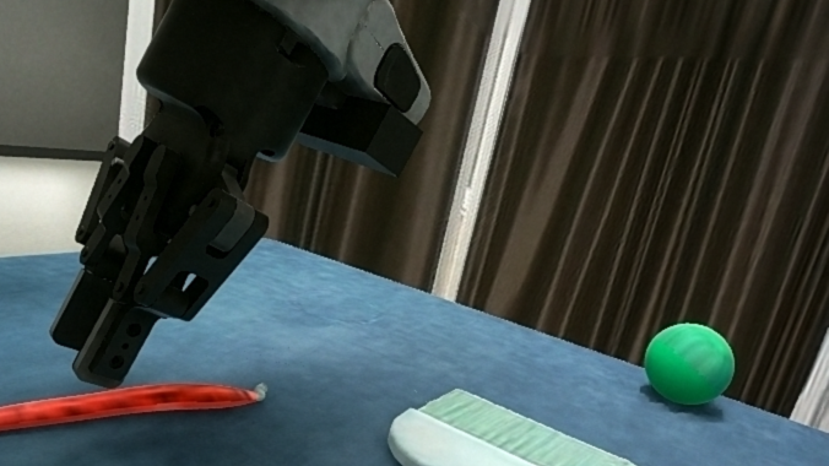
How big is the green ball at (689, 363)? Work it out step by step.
True size: about 6.1 cm
Endpoints: (689, 324), (689, 404)
Apparent size = 404 - 324 = 80 px
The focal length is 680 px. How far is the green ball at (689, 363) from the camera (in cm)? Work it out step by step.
Depth = focal length * true size / apparent size = 680 * 6.1 / 80 = 51.9 cm
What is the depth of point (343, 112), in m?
0.335
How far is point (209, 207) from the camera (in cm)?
26.0
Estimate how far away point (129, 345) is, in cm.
29.4
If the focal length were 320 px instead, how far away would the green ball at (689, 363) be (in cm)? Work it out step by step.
Depth = focal length * true size / apparent size = 320 * 6.1 / 80 = 24.4 cm
